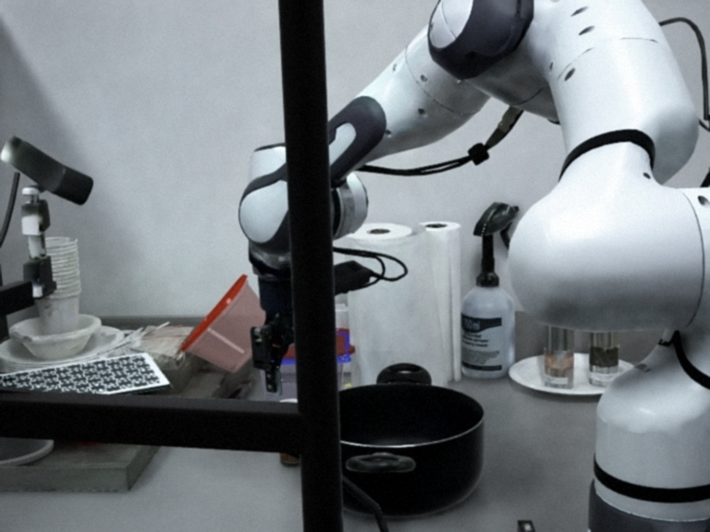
Out of the surface at (397, 80) and the surface at (26, 358), which one is the farther away? Use a full sentence.
=> Seen from the camera, of the surface at (397, 80) and the surface at (26, 358) the further one is the surface at (26, 358).
Which has more distance from the camera: the surface at (186, 173) or the surface at (33, 169)? Use a full sentence.
=> Ranking the surface at (33, 169) and the surface at (186, 173) by depth, the farther comes out as the surface at (186, 173).
depth from camera for the white spray bottle at (497, 329)
Use a full sentence.
=> The white spray bottle at (497, 329) lies at roughly 1.77 m from the camera.
I need to know which of the surface at (177, 100) and the surface at (85, 452) is farther from the camera. Use a full sentence.
=> Of the pair the surface at (177, 100) and the surface at (85, 452), the one farther out is the surface at (177, 100).
